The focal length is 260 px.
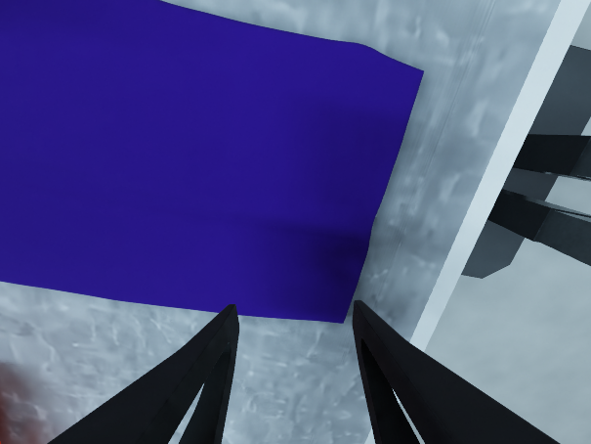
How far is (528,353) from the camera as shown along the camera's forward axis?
1195mm

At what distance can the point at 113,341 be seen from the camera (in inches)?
9.07

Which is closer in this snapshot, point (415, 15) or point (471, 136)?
point (415, 15)

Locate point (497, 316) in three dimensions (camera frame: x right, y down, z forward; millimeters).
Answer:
(904, 421, 1127)

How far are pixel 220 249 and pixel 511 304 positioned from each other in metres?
1.398

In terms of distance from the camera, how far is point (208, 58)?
0.497 feet

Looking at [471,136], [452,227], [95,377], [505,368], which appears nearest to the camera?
[471,136]

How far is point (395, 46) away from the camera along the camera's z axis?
0.152 metres

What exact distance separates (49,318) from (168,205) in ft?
0.512

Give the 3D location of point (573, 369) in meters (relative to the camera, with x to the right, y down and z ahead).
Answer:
(1.367, 0.722, 1.224)

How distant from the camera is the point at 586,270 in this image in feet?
3.422

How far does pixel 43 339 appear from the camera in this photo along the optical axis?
23.1cm

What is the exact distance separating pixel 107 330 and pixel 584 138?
56.8 centimetres

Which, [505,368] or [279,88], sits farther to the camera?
[505,368]

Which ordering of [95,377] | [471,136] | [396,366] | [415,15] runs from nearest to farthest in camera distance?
[396,366], [415,15], [471,136], [95,377]

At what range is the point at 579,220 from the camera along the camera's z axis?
1.009 ft

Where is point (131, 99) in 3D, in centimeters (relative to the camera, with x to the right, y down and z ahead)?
(-9.8, -7.3, 15.9)

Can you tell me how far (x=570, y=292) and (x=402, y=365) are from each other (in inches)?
61.68

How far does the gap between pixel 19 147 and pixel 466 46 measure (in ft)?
0.925

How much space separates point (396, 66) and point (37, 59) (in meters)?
0.205

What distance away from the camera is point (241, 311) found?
21.0 centimetres

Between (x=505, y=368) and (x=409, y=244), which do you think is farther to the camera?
(x=505, y=368)

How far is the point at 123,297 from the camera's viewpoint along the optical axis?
207mm
